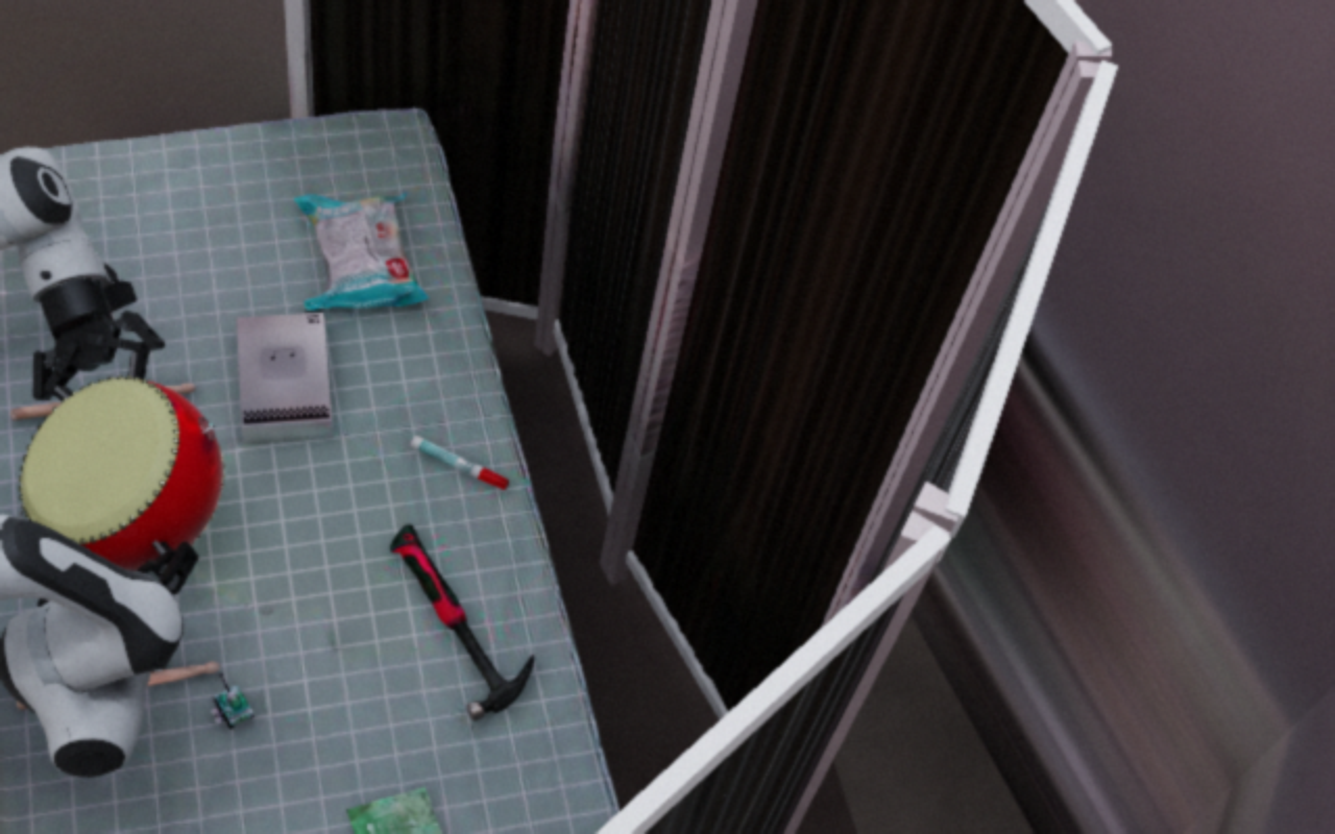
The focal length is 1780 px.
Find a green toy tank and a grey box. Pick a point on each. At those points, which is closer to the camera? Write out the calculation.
Green toy tank: at (238, 709), depth ~ 212.0 cm
Grey box: at (313, 434), depth ~ 235.0 cm
Depths: 212.0 < 235.0
Closer to the camera: green toy tank
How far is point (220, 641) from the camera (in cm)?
218.8
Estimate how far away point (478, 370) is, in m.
2.454
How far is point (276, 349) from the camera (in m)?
2.377
